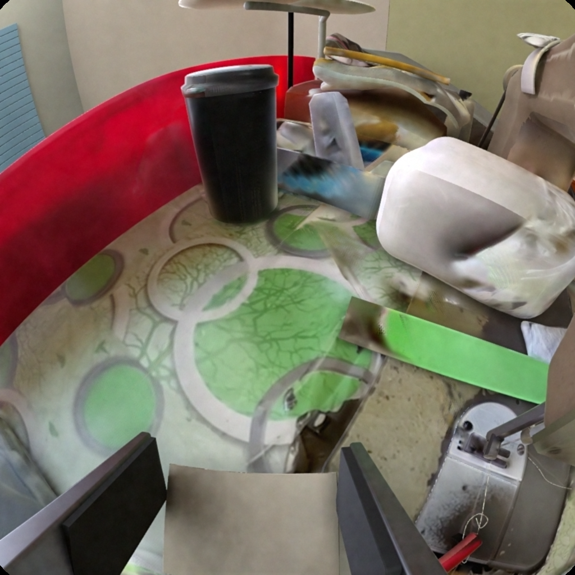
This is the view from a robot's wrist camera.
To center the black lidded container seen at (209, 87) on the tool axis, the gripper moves 3.9 cm left and 20.4 cm up.
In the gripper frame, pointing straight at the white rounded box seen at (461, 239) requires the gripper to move up.
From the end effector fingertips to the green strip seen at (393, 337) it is 12.3 cm.
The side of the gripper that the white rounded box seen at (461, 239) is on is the right.
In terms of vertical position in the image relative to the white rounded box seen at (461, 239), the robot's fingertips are further down.
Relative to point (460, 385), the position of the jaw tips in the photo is lower.
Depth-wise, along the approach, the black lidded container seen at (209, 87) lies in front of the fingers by 6.2 cm.
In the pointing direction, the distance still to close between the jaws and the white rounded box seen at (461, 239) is 7.6 cm.
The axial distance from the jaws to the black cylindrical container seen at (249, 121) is 9.0 cm.
